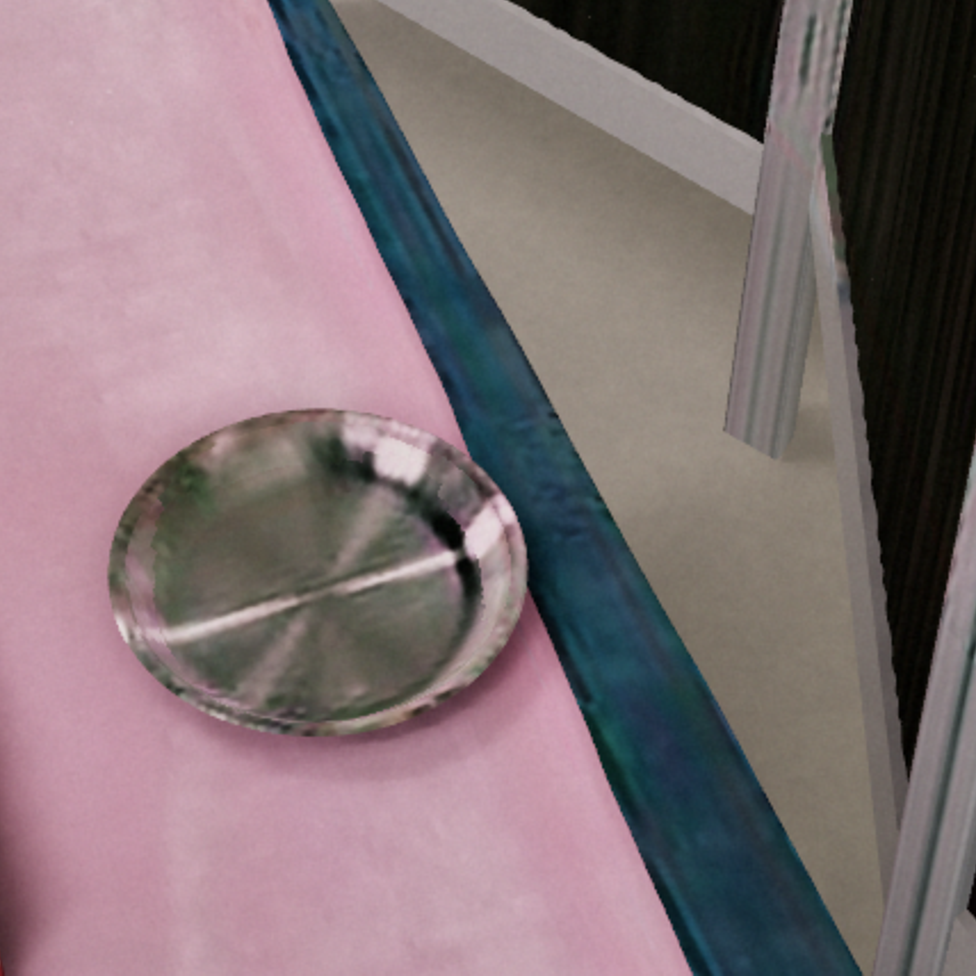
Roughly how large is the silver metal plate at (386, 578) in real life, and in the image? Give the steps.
Real size ~ 14.0 cm
Edges: (107, 572), (526, 572)
Size in pixels = 526 - 107 = 419 px
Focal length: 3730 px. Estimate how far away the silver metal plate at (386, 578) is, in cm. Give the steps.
Distance = focal length * real size / size in pixels = 3730 * 14.0 / 419 = 124.6 cm
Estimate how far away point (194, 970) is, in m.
1.161
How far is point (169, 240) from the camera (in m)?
1.370
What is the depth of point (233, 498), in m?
1.285
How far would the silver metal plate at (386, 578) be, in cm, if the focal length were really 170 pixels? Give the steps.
Distance = focal length * real size / size in pixels = 170 * 14.0 / 419 = 5.7 cm
